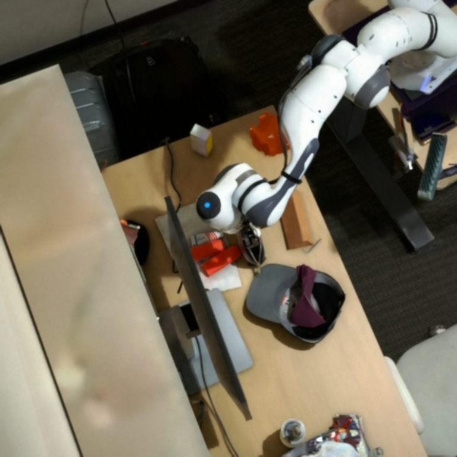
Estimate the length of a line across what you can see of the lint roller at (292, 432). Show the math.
Actual size ≈ 6.5 cm
Edges: (281, 427), (304, 438)
Size in the image = sqrt((304 - 281)^2 + (438 - 427)^2) = 25 px
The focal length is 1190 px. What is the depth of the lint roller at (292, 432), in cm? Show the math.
Distance = focal length * actual size / size in the image = 1190 * 6.5 / 25 = 309.4 cm
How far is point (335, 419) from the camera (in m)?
3.227
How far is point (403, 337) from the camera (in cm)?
406.5
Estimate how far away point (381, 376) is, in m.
3.258
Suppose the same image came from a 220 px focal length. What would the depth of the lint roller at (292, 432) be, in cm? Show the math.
Distance = focal length * actual size / size in the image = 220 * 6.5 / 25 = 57.2 cm
